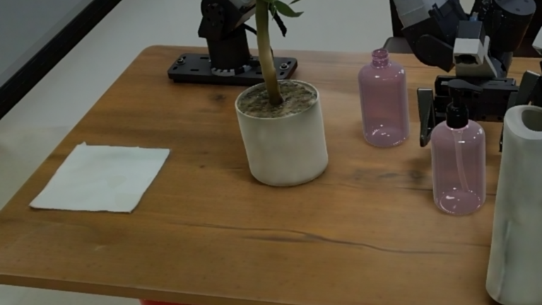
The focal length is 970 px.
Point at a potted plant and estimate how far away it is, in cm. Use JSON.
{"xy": [290, 123], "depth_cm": 120.7}
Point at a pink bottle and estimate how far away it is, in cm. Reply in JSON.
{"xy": [457, 180], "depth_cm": 115.0}
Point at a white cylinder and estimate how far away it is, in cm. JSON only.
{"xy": [531, 247], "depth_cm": 97.7}
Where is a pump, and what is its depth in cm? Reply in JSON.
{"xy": [458, 112], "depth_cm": 111.5}
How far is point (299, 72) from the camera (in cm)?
151.6
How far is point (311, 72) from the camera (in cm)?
151.2
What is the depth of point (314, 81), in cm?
149.0
